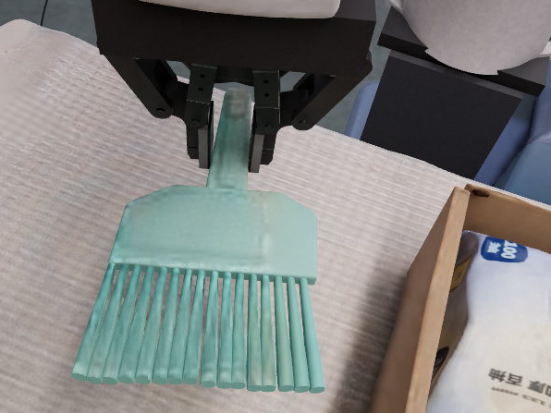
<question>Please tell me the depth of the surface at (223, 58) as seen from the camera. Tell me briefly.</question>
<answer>The z-distance from the camera to the surface at (223, 58) is 228 millimeters.</answer>
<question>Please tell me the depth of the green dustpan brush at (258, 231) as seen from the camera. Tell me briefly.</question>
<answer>The z-distance from the camera to the green dustpan brush at (258, 231) is 362 millimeters.</answer>
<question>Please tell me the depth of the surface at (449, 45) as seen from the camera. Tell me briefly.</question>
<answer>The z-distance from the camera to the surface at (449, 45) is 660 millimeters.</answer>
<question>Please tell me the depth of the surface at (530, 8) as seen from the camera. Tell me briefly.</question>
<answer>The z-distance from the camera to the surface at (530, 8) is 625 millimeters.</answer>
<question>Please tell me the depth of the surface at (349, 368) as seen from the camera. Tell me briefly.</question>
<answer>The z-distance from the camera to the surface at (349, 368) is 486 millimeters.</answer>
